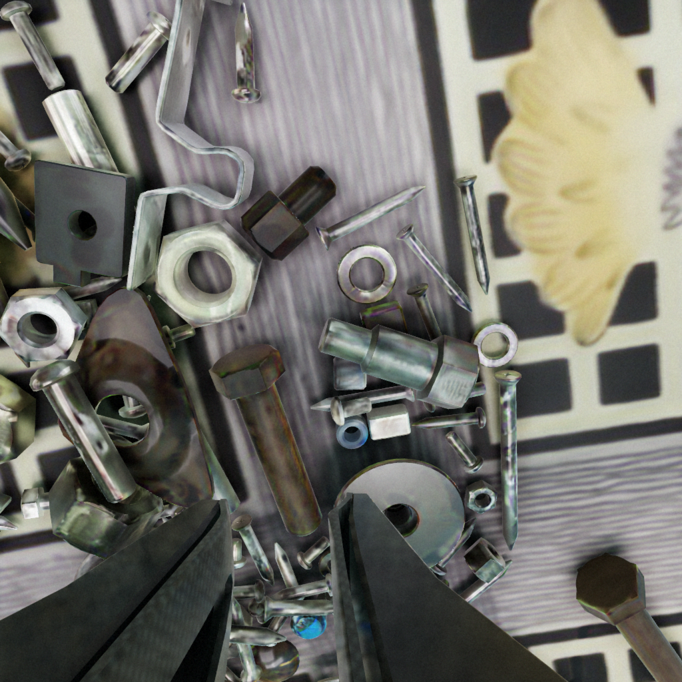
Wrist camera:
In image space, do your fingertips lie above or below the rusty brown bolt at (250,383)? below
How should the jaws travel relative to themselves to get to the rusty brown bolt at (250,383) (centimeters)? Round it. left: 1, up: 1, forward: 3
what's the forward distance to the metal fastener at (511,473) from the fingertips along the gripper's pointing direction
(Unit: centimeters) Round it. 4
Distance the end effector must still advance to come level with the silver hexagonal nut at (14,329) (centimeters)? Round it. 3
